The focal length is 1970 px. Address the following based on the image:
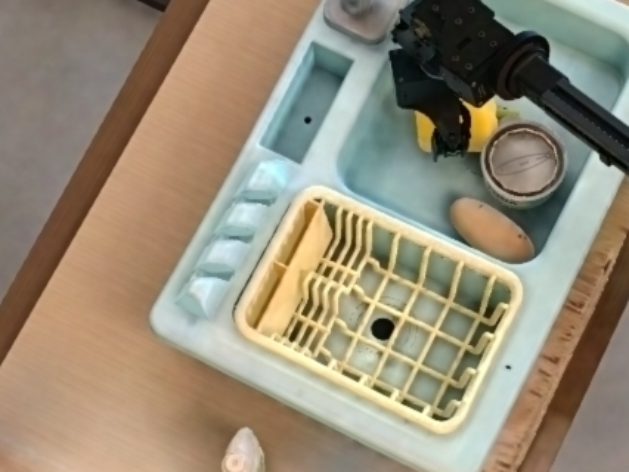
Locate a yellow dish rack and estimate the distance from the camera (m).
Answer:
(304,239), 1.443 m

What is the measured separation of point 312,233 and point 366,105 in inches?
4.45

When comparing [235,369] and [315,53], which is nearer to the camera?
[235,369]

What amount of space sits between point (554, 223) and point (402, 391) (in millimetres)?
179

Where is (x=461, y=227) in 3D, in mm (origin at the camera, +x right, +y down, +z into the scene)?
(111, -6, 1481)

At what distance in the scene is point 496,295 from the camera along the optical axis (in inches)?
57.37

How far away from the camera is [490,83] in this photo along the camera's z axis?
1.30 m

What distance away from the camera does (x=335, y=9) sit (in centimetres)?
149.4

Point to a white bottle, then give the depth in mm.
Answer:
[250,455], 1401 mm

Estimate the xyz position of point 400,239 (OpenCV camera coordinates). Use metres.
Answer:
(0.064, 0.003, 1.452)

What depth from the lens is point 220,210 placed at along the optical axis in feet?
4.78

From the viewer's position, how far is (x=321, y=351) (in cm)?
145.4

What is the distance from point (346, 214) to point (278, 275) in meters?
0.07

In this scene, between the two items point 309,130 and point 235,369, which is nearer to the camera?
point 235,369

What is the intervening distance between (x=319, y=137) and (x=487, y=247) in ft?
0.49

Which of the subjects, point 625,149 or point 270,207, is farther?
point 270,207

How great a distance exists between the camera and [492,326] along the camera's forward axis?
1.48 meters

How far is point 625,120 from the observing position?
1474 mm

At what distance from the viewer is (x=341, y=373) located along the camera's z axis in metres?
1.47
